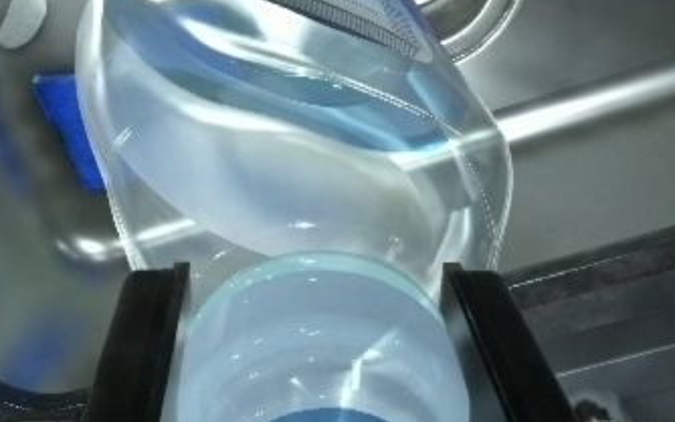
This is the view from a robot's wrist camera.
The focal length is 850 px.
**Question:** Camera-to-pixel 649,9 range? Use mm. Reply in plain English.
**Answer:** I'd estimate 487 mm.

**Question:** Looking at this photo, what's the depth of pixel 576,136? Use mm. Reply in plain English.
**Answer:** The camera is 497 mm from pixel 576,136.

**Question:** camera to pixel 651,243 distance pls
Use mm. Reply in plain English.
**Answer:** About 381 mm from the camera.

